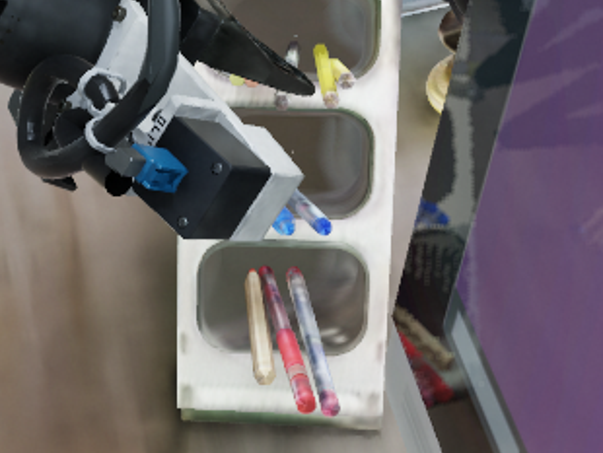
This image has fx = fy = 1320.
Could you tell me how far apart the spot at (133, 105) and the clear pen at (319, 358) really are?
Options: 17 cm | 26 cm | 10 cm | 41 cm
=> 26 cm
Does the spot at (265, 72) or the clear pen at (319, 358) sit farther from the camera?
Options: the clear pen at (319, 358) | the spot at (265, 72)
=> the clear pen at (319, 358)
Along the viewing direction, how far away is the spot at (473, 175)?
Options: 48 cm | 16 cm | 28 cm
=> 48 cm
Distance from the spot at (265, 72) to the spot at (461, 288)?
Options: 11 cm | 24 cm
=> 11 cm
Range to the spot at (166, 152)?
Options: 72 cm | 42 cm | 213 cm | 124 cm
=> 42 cm
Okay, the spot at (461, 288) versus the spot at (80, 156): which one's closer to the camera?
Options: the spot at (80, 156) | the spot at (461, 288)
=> the spot at (80, 156)
